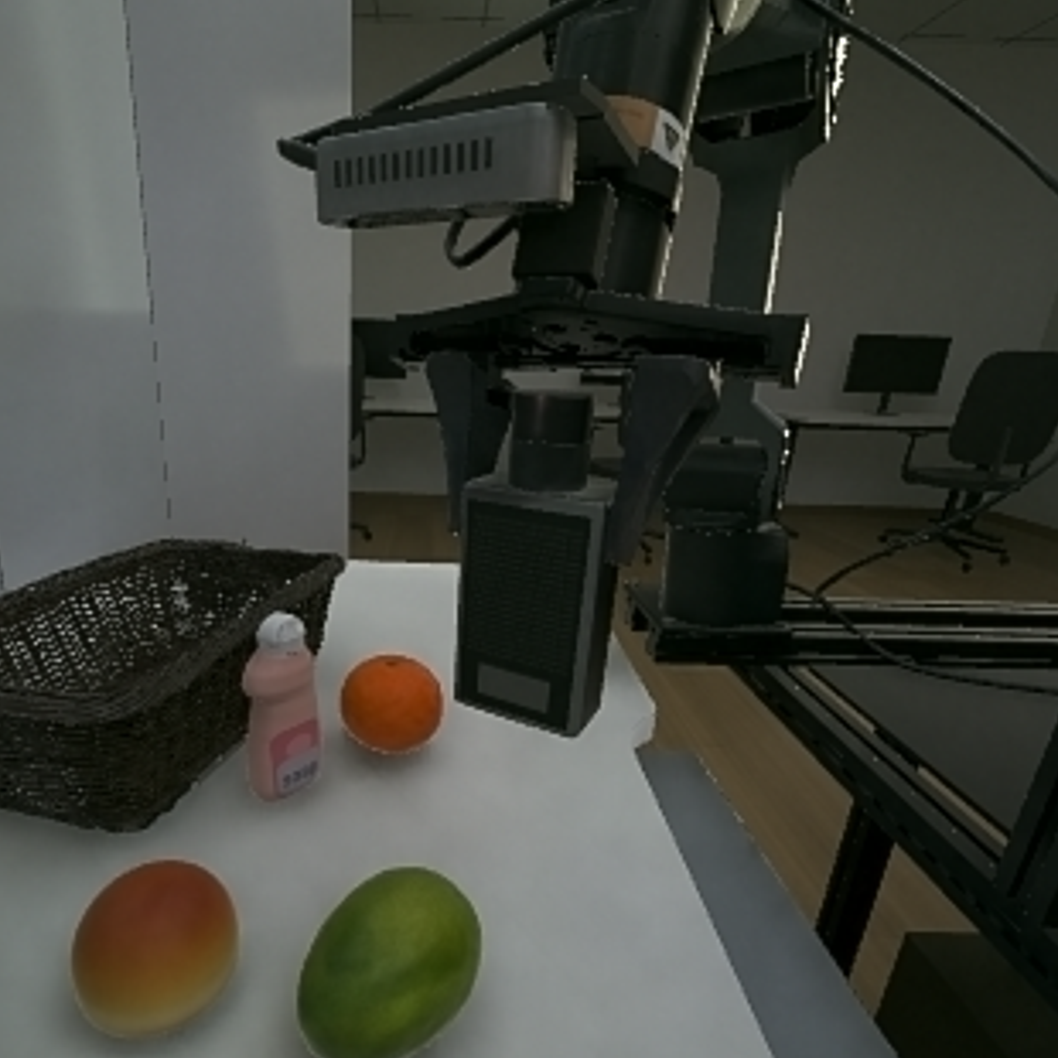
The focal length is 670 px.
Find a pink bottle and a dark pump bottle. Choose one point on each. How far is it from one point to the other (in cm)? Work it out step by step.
Pink bottle: at (271, 759), depth ≈ 40.4 cm
Dark pump bottle: at (513, 517), depth ≈ 26.3 cm
Gap in the image plane ≈ 18.2 cm
Depth gap = 40.4 - 26.3 = 14.1 cm
Total distance = sqrt(gap in the image plane^2 + depth gap^2) = sqrt(18.2^2 + 14.1^2) = 23.0 cm
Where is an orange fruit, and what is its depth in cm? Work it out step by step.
Position in the image: (404, 708)
Edges: (342, 704), (443, 704)
Apparent size = 443 - 342 = 101 px
Actual size ≈ 6.9 cm
Depth = focal length * actual size / apparent size = 670 * 6.9 / 101 = 45.8 cm
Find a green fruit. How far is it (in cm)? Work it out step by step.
Position in the image: (390, 984)
Edges: (329, 914), (444, 1030)
Apparent size = sqrt((444 - 329)^2 + (1030 - 914)^2) = 163 px
Actual size ≈ 6.1 cm
Depth = focal length * actual size / apparent size = 670 * 6.1 / 163 = 25.1 cm
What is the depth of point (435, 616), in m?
0.73
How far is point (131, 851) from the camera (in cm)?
37.7
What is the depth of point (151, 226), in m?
0.92
